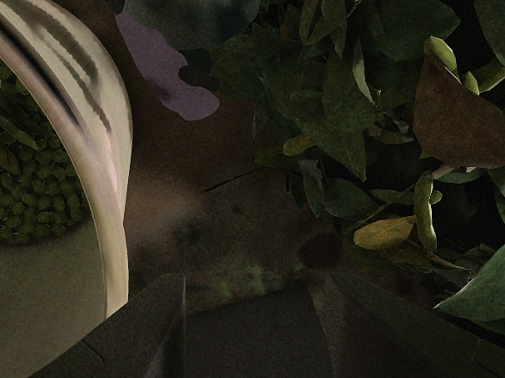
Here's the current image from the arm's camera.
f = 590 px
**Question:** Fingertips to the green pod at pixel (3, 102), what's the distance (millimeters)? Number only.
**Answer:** 359

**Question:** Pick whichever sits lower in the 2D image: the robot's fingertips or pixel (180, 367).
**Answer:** pixel (180, 367)

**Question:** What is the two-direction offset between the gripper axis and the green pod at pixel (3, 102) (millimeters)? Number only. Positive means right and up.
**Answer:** -149, -20

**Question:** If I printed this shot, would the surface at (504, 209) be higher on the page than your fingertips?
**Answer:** yes

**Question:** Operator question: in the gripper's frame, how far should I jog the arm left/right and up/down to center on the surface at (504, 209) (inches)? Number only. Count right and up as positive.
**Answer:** 6.1, -2.2

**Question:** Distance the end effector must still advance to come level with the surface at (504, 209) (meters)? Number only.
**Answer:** 0.201

